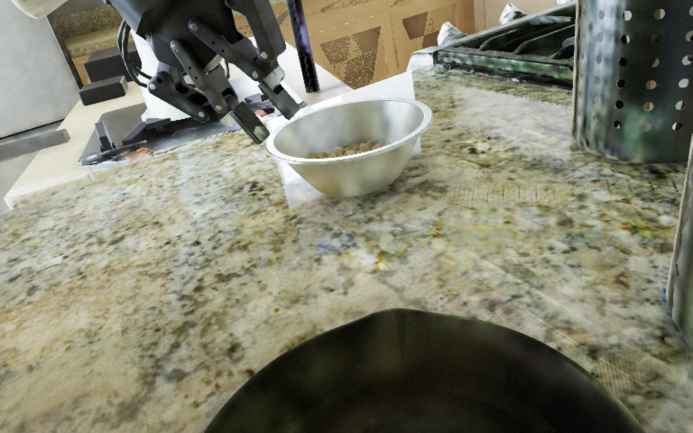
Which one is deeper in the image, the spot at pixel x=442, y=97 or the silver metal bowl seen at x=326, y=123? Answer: The spot at pixel x=442, y=97 is more distant.
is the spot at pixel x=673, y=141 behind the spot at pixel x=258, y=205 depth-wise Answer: Nope
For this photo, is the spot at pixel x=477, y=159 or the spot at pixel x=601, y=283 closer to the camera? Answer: Looks like the spot at pixel x=601, y=283.
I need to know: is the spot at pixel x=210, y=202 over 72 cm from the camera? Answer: Nope
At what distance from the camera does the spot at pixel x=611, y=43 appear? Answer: It's about 33.9 cm away.
